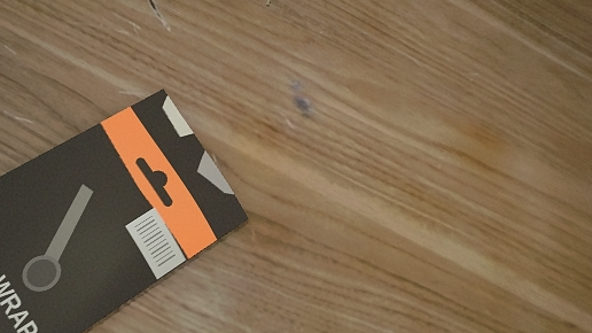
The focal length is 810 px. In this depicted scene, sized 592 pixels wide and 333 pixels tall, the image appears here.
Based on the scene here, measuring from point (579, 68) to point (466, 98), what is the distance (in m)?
0.099

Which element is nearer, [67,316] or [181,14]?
[67,316]

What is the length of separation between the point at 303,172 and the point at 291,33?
9.3cm

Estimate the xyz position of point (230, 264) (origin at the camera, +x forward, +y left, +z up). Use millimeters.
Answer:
(440, 36, -53)

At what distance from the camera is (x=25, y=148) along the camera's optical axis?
43.1 cm

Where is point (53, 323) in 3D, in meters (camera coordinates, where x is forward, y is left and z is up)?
(0.399, 0.118, -0.076)

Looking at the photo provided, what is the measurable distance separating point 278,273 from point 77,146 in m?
0.128

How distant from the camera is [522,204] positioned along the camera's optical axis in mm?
509

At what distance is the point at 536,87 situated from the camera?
546 millimetres

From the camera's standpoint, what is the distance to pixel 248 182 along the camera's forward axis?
460mm

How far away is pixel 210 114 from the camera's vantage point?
46.9cm

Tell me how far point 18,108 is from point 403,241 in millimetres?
228

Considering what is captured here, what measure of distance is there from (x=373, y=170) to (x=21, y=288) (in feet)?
0.685

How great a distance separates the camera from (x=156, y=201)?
431mm

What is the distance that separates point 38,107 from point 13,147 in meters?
0.027

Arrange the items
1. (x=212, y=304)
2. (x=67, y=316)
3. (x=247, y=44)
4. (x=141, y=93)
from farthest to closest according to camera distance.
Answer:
1. (x=247, y=44)
2. (x=141, y=93)
3. (x=212, y=304)
4. (x=67, y=316)

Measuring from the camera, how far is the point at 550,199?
0.516m

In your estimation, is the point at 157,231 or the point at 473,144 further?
the point at 473,144

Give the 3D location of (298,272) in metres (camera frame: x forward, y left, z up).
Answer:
(0.449, -0.002, -0.059)

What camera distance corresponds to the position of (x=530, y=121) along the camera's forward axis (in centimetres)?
53.5

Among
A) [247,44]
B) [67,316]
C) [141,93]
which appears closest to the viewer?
[67,316]

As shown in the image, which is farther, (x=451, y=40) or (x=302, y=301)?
(x=451, y=40)

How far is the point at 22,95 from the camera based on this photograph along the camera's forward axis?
0.440m
